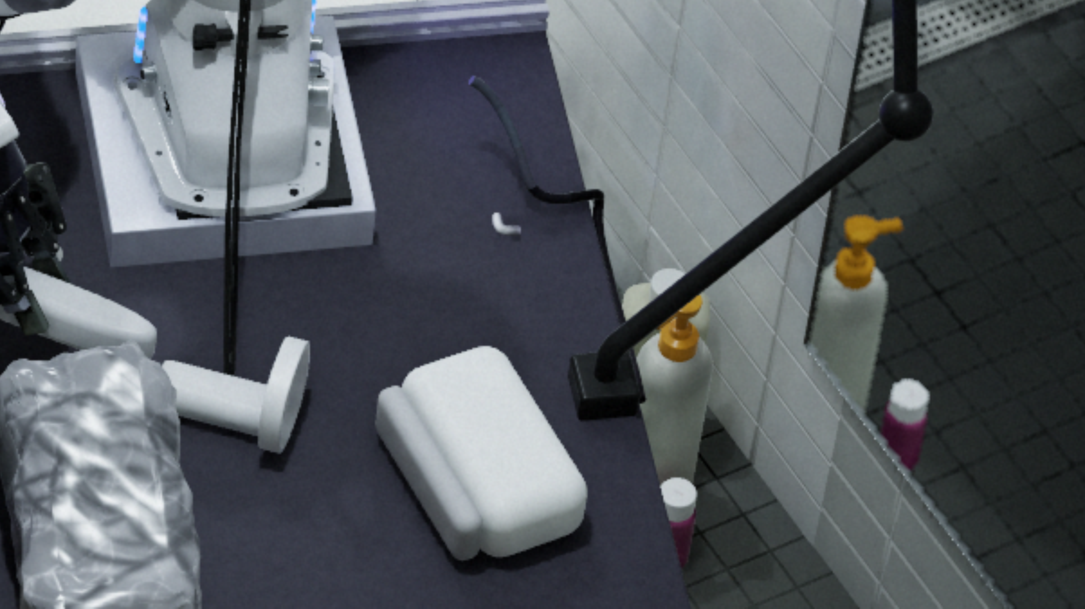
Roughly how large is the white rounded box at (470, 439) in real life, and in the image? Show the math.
True span ≈ 17.5 cm
Edges: (425, 365), (535, 545)
Span in the image = √((535 − 425)² + (545 − 365)²) = 211 px
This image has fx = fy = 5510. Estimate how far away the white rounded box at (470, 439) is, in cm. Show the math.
Depth = focal length × true span ÷ span in the image = 5510 × 17.5 ÷ 211 = 457.0 cm
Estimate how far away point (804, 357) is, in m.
5.391
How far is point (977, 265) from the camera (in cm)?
499.0
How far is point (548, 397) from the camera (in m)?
4.495
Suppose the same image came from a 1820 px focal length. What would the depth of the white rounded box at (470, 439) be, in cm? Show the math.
Depth = focal length × true span ÷ span in the image = 1820 × 17.5 ÷ 211 = 150.9 cm
